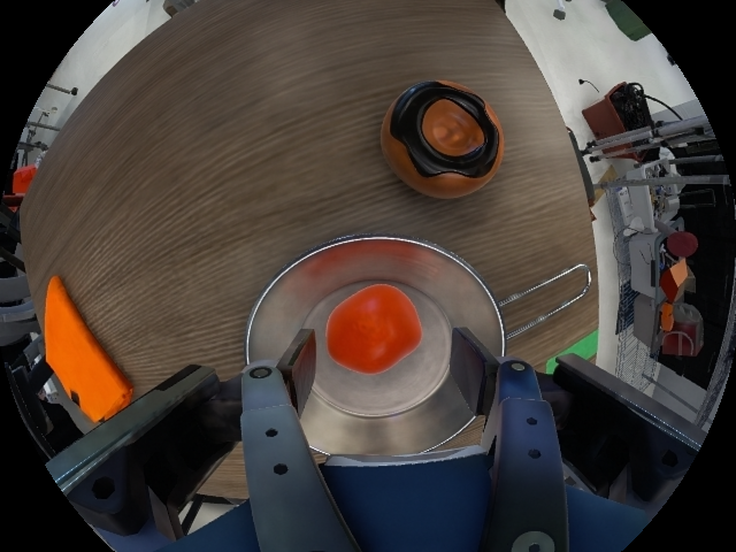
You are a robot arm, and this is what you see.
Say which is nearer to the lens: the cable basket at <602, 110> or the orange cloth at <101, 396>. Use a full sentence. Looking at the cable basket at <602, 110> and the orange cloth at <101, 396>, the camera sits closer to the orange cloth.
From the camera, how far is the point at <197, 51>? Use a full sentence. The estimated depth of the point at <197, 51> from the camera is 10.3 cm.
Estimate how far the orange cloth at <101, 396> lies from the cable basket at <602, 110> in the physical scene. Use a full sentence. The segment joining the cable basket at <602, 110> and the orange cloth at <101, 396> has a length of 156.4 cm.
How far back from the lens is the point at <431, 192>? Use a full sentence. Seen from the camera, the point at <431, 192> lies at a depth of 11.5 cm.
distance camera the point at <485, 196>
Use a full sentence. Along the camera's viewing axis, the point at <485, 196> is 12.8 cm out.
what is distance of the point at <400, 487> to the camera
Use a full sentence. The point at <400, 487> has a depth from the camera of 3.3 cm.
